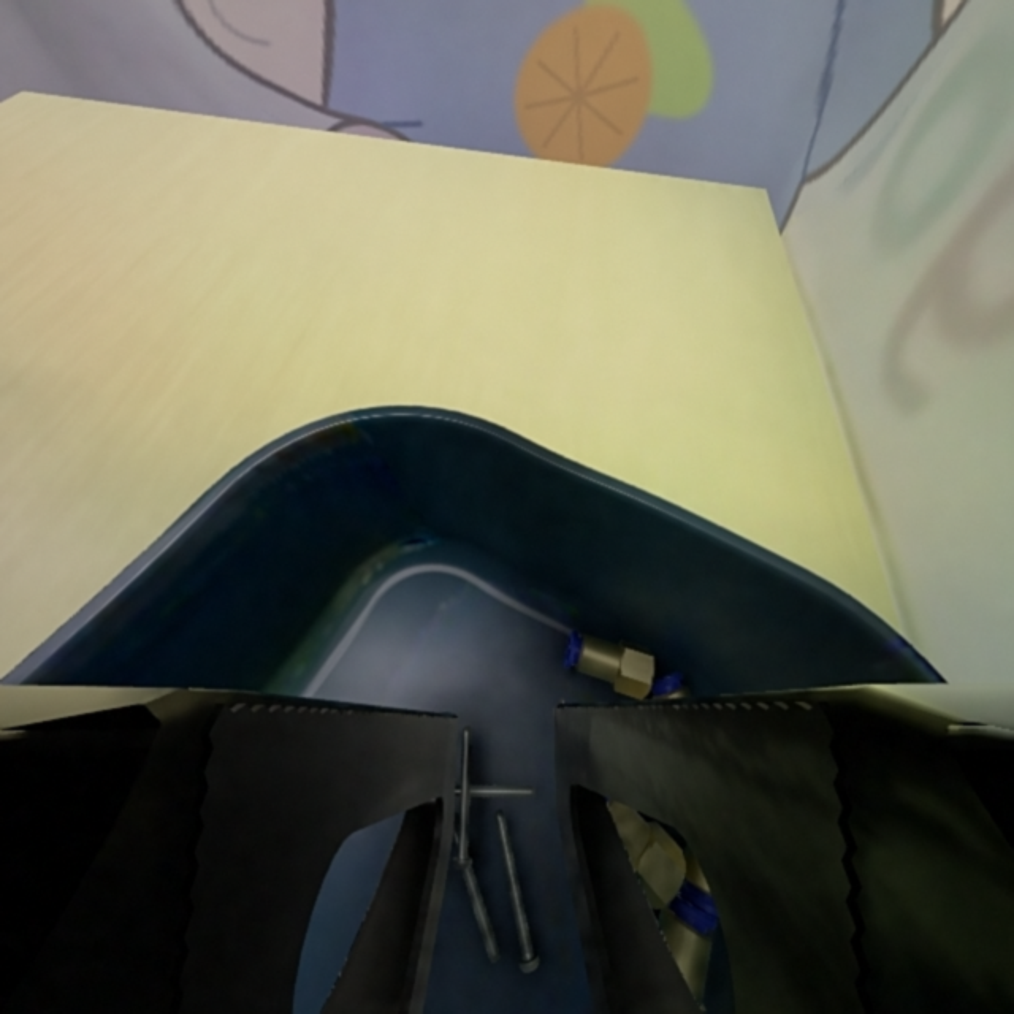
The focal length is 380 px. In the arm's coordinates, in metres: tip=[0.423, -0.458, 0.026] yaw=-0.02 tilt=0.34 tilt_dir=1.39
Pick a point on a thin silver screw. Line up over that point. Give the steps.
Thin silver screw: at (461, 854)
Spot straight below the gripper: (497, 725)
Error right in the picture: about -0.009 m
Error up in the picture: about -0.030 m
Picture right, in the arm's axes = (cos(yaw), sin(yaw)) = (cos(-0.02), sin(-0.02)) = (1.000, -0.020)
Picture up, in the arm's axes = (-sin(yaw), cos(yaw)) = (0.020, 1.000)
Move = error right * picture right + error up * picture up = -0.009 * (1.000, -0.020) + (-0.030) * (0.020, 1.000) = (-0.010, -0.030) m
New position = tip + move = (0.423, -0.458) + (-0.010, -0.030) = (0.413, -0.488) m
Distance to move = sqrt((-0.010)^2 + (-0.030)^2) = 0.032 m
Lined up to begin with (within 0.02 m)? 0.032 >= 0.02, so no
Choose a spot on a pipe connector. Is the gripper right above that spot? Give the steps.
Pipe connector: at (639, 669)
Spot straight below the gripper: (497, 725)
Error right in the picture: about 0.044 m
Error up in the picture: about 0.016 m
Picture right, in the arm's axes = (cos(yaw), sin(yaw)) = (cos(-0.02), sin(-0.02)) = (1.000, -0.020)
Picture up, in the arm's axes = (-sin(yaw), cos(yaw)) = (0.020, 1.000)
Move = error right * picture right + error up * picture up = 0.044 * (1.000, -0.020) + 0.016 * (0.020, 1.000) = (0.044, 0.015) m
New position = tip + move = (0.423, -0.458) + (0.044, 0.015) = (0.467, -0.443) m
Distance to move = sqrt(0.044^2 + 0.015^2) = 0.046 m
Lined up (within 0.02 m)? 0.046 >= 0.02, so no
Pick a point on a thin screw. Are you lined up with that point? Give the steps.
Thin screw: at (472, 883)
Spot straight below the gripper: (497, 725)
Error right in the picture: about -0.006 m
Error up in the picture: about -0.037 m
Picture right, in the arm's axes = (cos(yaw), sin(yaw)) = (cos(-0.02), sin(-0.02)) = (1.000, -0.020)
Picture up, in the arm's axes = (-sin(yaw), cos(yaw)) = (0.020, 1.000)
Move = error right * picture right + error up * picture up = -0.006 * (1.000, -0.020) + (-0.037) * (0.020, 1.000) = (-0.007, -0.037) m
New position = tip + move = (0.423, -0.458) + (-0.007, -0.037) = (0.416, -0.495) m
Distance to move = sqrt((-0.007)^2 + (-0.037)^2) = 0.038 m
Lined up (within 0.02 m)? 0.038 >= 0.02, so no
